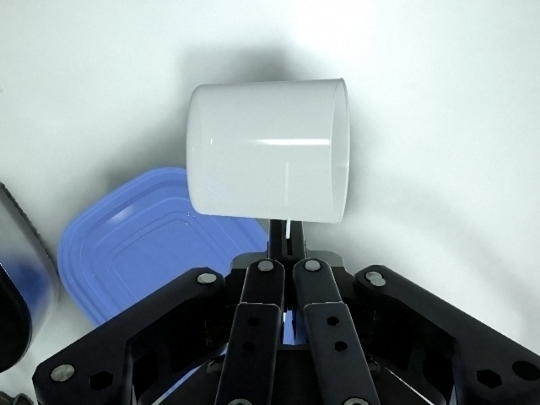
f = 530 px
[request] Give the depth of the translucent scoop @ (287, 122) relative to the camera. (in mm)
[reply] About 157 millimeters.
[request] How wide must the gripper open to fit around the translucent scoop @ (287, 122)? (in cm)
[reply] Probably around 4.8 centimeters.
